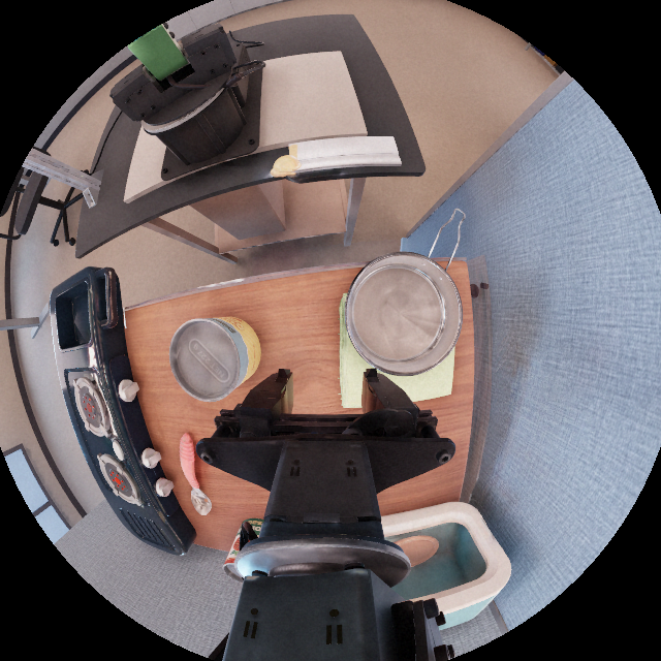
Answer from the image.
> Which way is the silver metal pan located at [391, 304] from the gripper, left or right? Answer in a sentence.
To line up with the silver metal pan located at [391, 304], the gripper must shift right.
> gripper to the spoon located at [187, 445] move?? left right up down fwd back
Round it. Answer in a sentence.
The end effector reaches the spoon with its fingertips after moving 16 cm to the left, 11 cm down and 6 cm forward.
> how far do the fingers have to go forward to get to the silver metal pan located at [391, 304]
Round it. Answer in a sentence.
In the pointing direction, the distance still to close between the jaws and the silver metal pan located at [391, 304] is 7 cm.
